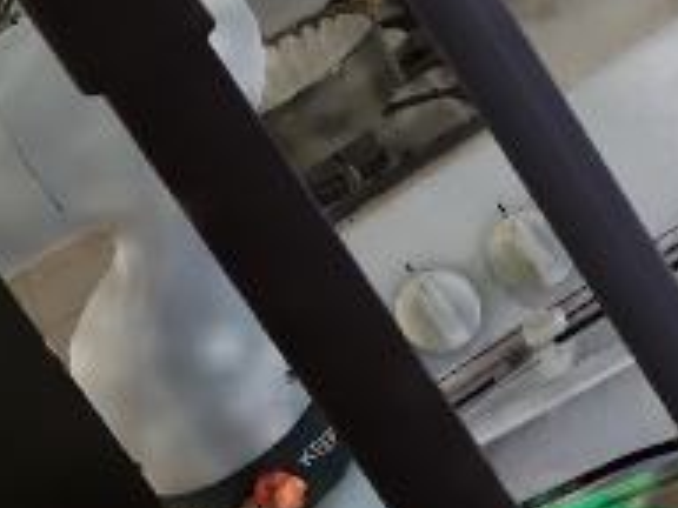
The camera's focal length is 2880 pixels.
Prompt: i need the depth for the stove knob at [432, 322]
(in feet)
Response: roughly 6.5 ft

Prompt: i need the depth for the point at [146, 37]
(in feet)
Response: roughly 3.4 ft

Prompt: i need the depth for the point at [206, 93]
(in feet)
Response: roughly 3.4 ft

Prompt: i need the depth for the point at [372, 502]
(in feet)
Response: roughly 5.0 ft

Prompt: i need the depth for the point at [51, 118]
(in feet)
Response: roughly 4.7 ft

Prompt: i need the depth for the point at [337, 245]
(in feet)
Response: roughly 3.5 ft

